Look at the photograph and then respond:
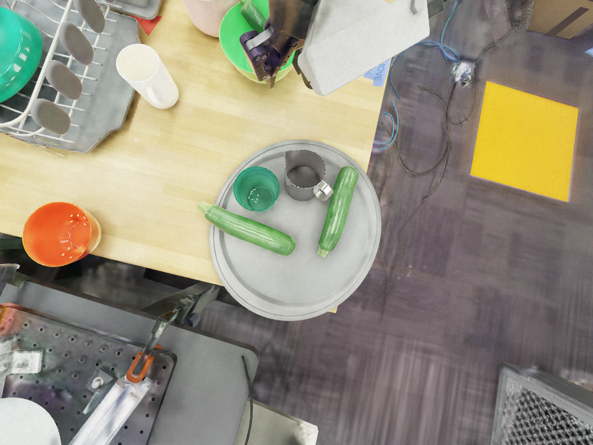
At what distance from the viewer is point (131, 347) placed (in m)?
0.37

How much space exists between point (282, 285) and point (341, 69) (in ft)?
1.17

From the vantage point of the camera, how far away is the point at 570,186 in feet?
4.21

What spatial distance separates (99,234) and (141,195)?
0.10m

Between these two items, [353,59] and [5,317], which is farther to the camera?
[5,317]

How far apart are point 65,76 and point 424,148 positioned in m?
1.42

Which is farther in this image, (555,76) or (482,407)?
(555,76)

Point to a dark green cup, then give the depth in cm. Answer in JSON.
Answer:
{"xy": [247, 189], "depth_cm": 43.1}

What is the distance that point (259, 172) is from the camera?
393 mm

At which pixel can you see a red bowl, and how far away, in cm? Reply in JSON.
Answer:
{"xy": [76, 234], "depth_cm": 42.3}

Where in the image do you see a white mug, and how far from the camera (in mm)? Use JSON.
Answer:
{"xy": [147, 70], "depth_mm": 431}

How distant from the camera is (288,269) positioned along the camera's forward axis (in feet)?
1.44

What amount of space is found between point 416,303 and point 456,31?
161.2 cm

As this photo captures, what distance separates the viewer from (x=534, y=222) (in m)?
1.25

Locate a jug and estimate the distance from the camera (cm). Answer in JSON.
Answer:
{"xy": [302, 168], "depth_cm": 45.8}

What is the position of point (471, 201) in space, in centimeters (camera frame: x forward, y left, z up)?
(124.0, -96.8, 11.7)

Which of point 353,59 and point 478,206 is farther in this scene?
point 478,206

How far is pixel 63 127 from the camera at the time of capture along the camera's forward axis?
35.1 centimetres

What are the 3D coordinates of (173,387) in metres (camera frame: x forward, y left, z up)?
(0.377, 0.208, -0.278)

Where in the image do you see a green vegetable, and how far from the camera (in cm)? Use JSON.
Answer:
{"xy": [348, 174], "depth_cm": 41.9}

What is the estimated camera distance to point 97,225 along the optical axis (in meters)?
0.40

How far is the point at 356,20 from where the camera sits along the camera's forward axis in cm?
18.9
